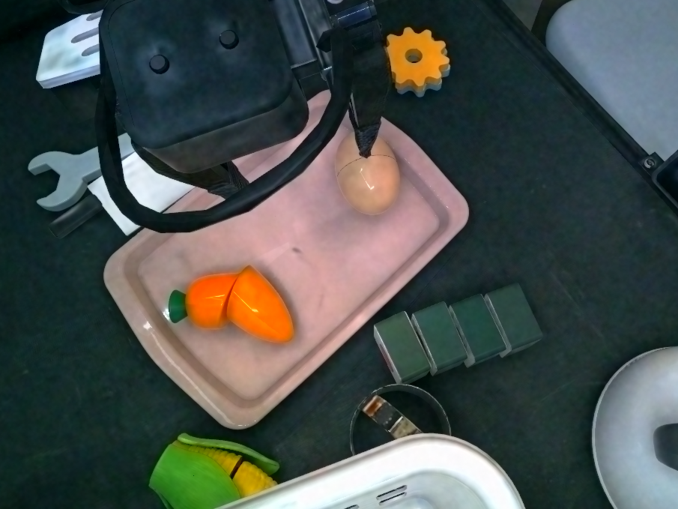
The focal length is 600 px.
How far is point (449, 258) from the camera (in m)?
0.416
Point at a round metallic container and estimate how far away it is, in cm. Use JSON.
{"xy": [398, 423], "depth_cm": 30.5}
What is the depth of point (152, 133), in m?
0.160
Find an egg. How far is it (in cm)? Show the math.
Pixel: (359, 185)
Opposite edges: (343, 195), (399, 176)
Size in the image = √((399 − 343)² + (195 − 176)²) = 59 px
Actual size ≈ 4.0 cm
Distance from the camera = focal length × actual size ÷ size in the image = 600 × 4.0 ÷ 59 = 40.7 cm
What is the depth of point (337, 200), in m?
0.427
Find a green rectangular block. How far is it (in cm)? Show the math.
Pixel: (395, 352)
Opposite edges: (387, 318), (416, 379)
Size in the image = √((416 − 387)² + (379 − 318)²) = 68 px
Actual size ≈ 4.1 cm
Distance from the camera = focal length × actual size ÷ size in the image = 600 × 4.1 ÷ 68 = 36.2 cm
